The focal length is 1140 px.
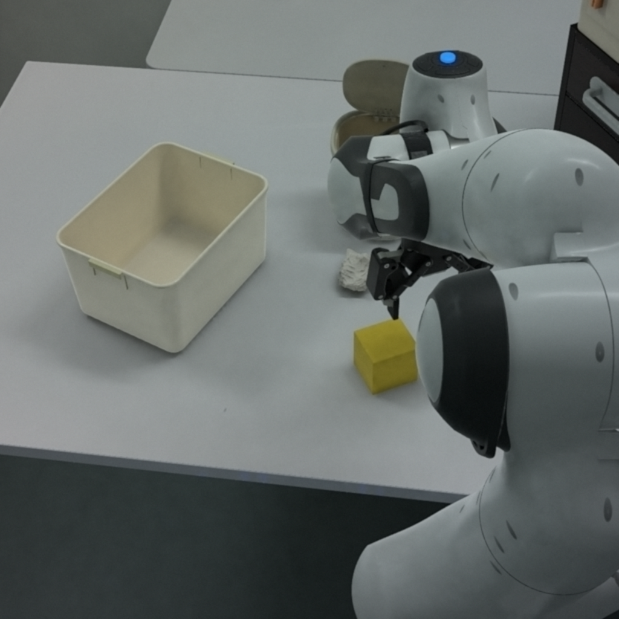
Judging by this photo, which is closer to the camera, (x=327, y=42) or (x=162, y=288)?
(x=162, y=288)

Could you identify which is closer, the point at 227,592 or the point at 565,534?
the point at 565,534

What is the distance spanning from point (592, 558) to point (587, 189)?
239mm

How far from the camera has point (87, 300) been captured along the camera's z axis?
1481 millimetres

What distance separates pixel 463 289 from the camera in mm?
709

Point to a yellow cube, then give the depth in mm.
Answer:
[387, 341], 1391 mm

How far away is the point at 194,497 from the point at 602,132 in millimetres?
1068

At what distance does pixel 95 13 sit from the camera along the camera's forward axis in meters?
2.563

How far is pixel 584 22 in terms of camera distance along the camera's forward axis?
61.69 inches

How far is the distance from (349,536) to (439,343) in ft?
4.876

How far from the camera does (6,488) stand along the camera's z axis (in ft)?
7.320

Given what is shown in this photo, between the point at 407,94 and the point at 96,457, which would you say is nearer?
the point at 407,94

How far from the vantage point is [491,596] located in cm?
85.8

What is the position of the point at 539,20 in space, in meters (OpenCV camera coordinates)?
(0.404, -0.509, 2.001)

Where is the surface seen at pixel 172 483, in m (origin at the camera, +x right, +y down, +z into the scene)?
(-0.268, 0.342, 2.229)

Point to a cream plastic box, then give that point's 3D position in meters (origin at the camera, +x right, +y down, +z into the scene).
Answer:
(184, 265), at (-0.173, -0.062, 1.578)

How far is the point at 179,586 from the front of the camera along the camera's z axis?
81.49 inches

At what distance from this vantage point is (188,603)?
2.045 meters

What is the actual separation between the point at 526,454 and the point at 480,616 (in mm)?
216
